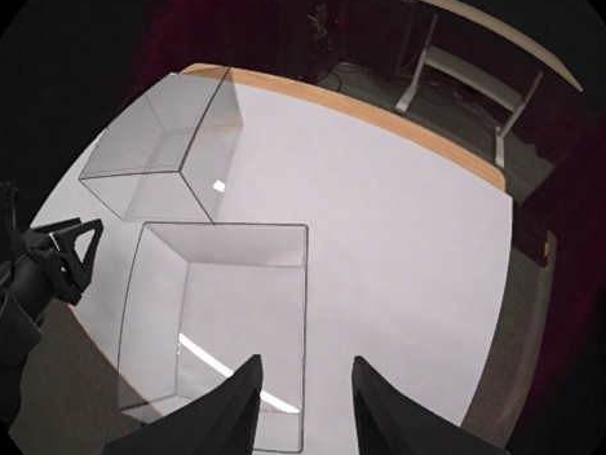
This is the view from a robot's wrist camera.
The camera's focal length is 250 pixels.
nearer of the clear plastic case at column 154, row 146 and point column 363, row 379	Point column 363, row 379.
depth reading for point column 76, row 270	0.17 meters.
point column 474, row 449 depth from viewpoint	0.03 meters.
est. distance the clear plastic case at column 154, row 146 to point column 96, row 241	0.13 meters.
point column 39, row 230–point column 76, row 270 distance	0.08 meters.
point column 39, row 230 depth estimate	0.17 meters.
point column 374, row 414 observed depth	0.06 meters.
